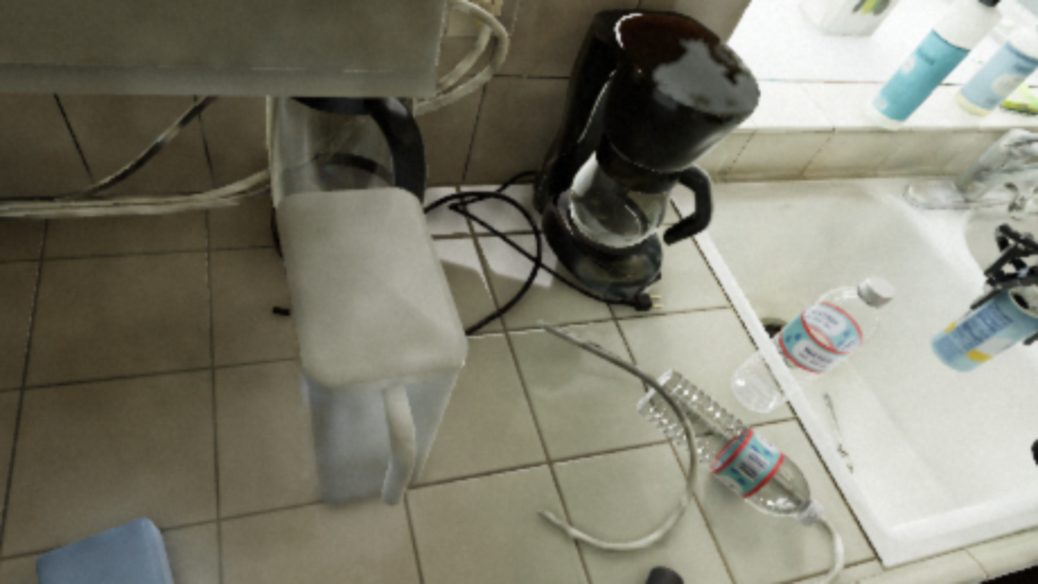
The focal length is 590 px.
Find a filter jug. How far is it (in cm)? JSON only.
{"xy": [386, 334], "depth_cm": 36.3}
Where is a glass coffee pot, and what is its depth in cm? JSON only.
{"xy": [630, 197], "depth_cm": 65.3}
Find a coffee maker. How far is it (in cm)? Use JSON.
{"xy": [689, 107], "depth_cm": 52.5}
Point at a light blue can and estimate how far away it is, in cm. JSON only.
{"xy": [960, 341], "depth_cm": 78.8}
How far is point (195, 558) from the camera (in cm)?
48.8
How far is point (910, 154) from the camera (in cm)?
98.6
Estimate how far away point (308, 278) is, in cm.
37.5
